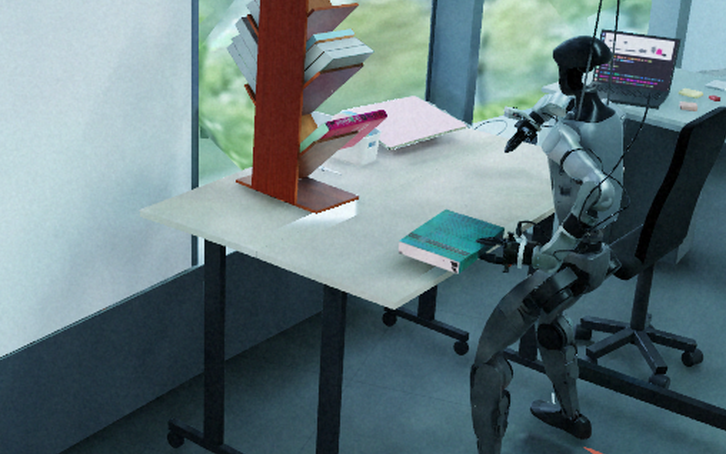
Q: How far off is the pink book @ [342, 126] from whoever took this picture (m)? A rough figure will do. Number only.
A: 3.2
Q: Tell me how far into the scene the office chair @ [655, 236] sits, measured from the camera. Report lengths in m. A rough figure will do. Number only.
A: 3.8
Q: How far away does the teal book @ [453, 237] sit from the point where this was shot (m)? A rough figure will do. Number only.
A: 3.0
Q: Less than 2 m from the camera: is that where the spot at pixel [199, 216] is? Answer yes or no.
A: no
Q: Tell me by how much the spot at pixel [686, 167] is farther from the camera than the spot at pixel [273, 259]. Report lengths in m. A rough figure will do. Number only.
A: 0.7
Q: Give the depth of the wooden bookshelf @ [297, 16] relative to the camera. Report lengths in m. A rough figure will do. Number only.
A: 3.1
Q: Which is farther from the spot the photo was taken from, the spot at pixel [468, 210] or the spot at pixel [379, 319]?
A: spot at pixel [379, 319]
